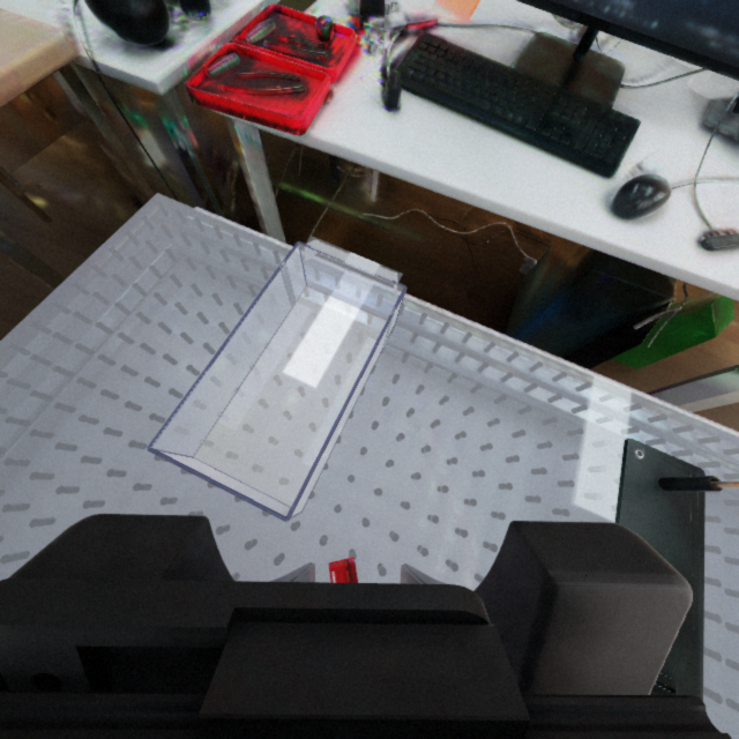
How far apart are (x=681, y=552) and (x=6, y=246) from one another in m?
1.03

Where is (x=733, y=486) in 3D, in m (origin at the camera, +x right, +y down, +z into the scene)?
(0.257, 0.083, 0.214)

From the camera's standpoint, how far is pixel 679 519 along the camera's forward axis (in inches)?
10.01

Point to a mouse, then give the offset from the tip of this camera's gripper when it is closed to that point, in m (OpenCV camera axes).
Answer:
[644, 189], offset (0.408, -0.356, 0.304)

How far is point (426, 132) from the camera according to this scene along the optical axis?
20.33 inches

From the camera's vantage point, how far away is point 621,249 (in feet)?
1.49

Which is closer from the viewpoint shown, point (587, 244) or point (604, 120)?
point (587, 244)

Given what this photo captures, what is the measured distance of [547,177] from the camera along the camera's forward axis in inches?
19.54

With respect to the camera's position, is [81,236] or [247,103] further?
[81,236]

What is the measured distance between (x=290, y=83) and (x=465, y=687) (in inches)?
28.71

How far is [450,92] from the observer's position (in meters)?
0.54

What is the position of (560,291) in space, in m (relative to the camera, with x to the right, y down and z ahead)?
(0.544, -0.222, 0.863)

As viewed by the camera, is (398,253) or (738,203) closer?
(738,203)

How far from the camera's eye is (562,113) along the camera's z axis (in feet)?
1.76

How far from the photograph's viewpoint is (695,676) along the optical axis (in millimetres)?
216

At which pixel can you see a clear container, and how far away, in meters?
(298,342), 0.291 meters

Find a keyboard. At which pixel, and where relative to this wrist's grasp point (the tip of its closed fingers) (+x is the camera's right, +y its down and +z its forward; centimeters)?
(567, 134), offset (34.8, -49.9, 38.4)

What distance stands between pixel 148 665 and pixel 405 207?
1615 mm

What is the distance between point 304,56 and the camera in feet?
1.80

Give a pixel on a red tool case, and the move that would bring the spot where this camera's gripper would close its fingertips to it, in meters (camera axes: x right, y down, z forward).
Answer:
(246, 75), offset (-0.203, -0.590, 0.373)

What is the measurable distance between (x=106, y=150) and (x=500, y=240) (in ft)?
5.07
